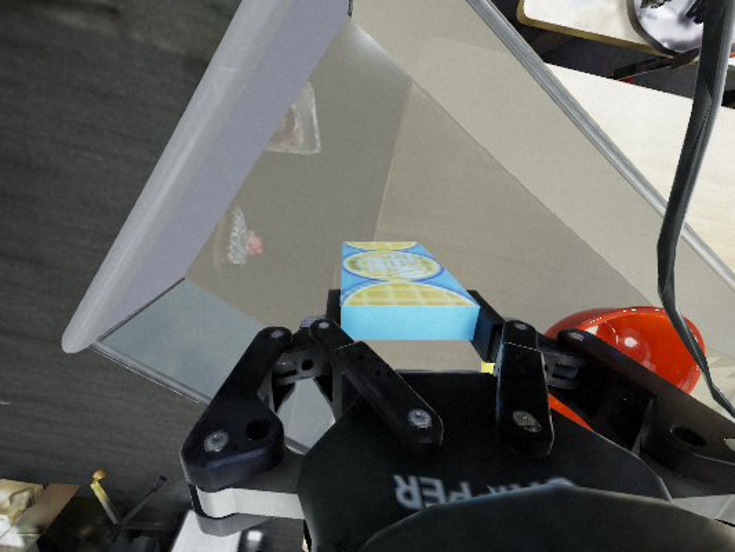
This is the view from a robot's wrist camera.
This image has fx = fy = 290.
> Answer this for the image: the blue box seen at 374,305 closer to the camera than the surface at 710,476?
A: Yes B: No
B: No
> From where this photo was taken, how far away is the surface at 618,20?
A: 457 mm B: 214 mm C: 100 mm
A: 457 mm
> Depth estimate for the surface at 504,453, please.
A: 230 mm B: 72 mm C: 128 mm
B: 72 mm
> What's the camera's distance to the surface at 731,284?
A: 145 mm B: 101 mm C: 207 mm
C: 207 mm
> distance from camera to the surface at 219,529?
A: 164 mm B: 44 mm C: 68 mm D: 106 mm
C: 68 mm
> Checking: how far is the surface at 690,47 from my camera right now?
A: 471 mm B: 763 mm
A: 471 mm
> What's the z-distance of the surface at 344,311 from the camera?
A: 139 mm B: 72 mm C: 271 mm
A: 139 mm
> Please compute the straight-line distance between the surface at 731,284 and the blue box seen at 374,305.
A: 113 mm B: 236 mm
B: 236 mm
